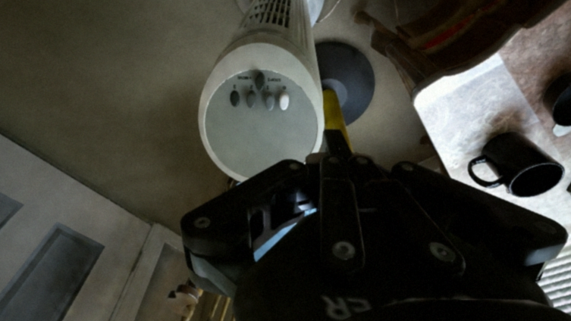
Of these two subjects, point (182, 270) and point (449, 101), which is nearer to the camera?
point (449, 101)

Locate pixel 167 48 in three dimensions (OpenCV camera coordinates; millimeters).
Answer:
(-412, -389, 978)

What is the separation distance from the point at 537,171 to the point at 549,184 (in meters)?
0.032

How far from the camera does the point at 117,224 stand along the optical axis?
1403 mm

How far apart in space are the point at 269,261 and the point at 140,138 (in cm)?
130.8

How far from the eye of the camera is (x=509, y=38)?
1.411 ft

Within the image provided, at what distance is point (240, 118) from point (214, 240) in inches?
9.74

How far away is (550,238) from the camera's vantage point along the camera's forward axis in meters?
0.086

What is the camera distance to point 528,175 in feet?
1.743

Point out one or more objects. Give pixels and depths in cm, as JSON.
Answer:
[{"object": "wooden chair", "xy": [178, 303], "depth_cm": 76.5}, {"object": "black mug", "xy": [531, 163], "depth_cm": 46.7}]

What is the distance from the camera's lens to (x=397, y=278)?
0.075 meters

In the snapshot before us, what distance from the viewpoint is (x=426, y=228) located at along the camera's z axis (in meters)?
0.083

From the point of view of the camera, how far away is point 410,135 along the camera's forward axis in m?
1.206

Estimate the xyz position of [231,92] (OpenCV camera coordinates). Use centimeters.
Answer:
(-5.9, -7.4, 30.6)

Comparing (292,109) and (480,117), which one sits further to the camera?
(480,117)

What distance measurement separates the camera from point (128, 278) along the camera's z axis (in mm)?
1325

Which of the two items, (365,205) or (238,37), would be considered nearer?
(365,205)

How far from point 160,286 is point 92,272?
338 millimetres
